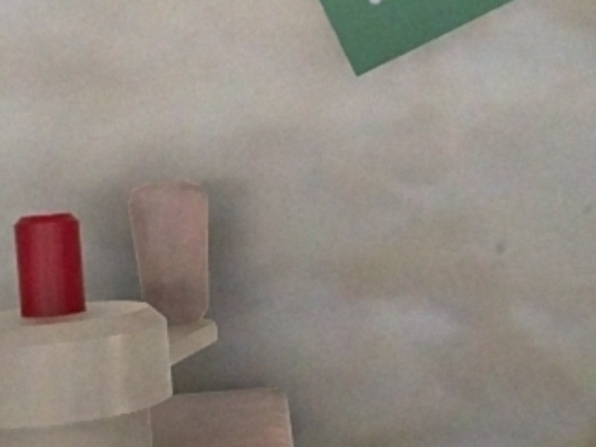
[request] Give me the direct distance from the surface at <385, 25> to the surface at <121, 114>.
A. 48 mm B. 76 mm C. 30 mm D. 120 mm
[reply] A
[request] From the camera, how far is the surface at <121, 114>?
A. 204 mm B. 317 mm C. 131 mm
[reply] A
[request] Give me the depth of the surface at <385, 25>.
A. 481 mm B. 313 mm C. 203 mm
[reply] C
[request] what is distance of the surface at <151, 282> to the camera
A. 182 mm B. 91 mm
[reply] A
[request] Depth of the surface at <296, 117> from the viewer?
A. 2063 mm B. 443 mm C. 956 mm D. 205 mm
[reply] D
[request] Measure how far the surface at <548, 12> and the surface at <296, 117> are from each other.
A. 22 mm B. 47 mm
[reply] B
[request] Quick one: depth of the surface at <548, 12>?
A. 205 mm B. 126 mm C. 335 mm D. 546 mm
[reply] A
